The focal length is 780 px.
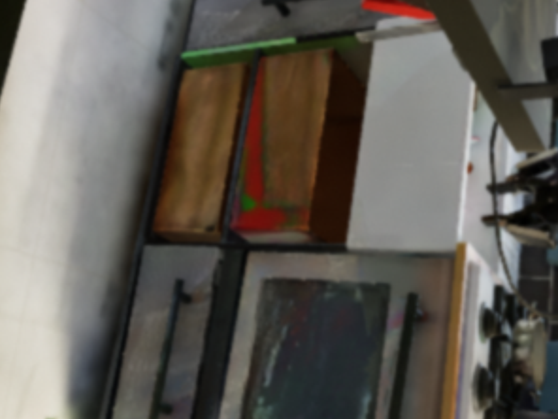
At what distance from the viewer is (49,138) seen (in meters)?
1.130

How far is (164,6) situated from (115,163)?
31.7cm

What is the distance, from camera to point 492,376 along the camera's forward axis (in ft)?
3.238

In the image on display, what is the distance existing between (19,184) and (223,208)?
1.433 ft

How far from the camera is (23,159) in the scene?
1.084 meters

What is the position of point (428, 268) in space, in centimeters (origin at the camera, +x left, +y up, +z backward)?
(-18.9, -7.5, -100.3)

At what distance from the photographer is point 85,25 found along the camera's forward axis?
1.200m

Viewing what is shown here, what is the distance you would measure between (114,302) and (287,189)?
0.354m

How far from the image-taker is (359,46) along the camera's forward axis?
1204mm

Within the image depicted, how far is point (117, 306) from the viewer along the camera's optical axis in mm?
1262

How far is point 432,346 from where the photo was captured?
0.968 metres

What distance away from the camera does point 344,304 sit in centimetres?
104.9

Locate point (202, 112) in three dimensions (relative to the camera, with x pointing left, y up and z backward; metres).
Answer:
(0.126, 0.159, -1.273)

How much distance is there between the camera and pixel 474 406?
933 mm

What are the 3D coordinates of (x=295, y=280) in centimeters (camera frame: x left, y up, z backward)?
(-2.2, -9.9, -109.5)
